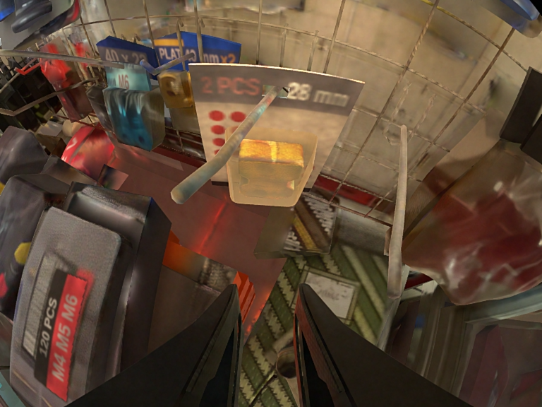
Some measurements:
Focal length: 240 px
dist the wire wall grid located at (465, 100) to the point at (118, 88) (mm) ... 295
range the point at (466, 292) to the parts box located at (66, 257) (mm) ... 330
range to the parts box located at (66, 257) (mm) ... 89
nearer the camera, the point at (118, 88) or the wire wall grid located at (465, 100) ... wire wall grid located at (465, 100)
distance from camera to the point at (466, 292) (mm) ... 185
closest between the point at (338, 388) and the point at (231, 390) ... point at (338, 388)
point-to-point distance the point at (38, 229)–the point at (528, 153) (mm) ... 262
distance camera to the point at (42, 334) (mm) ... 70
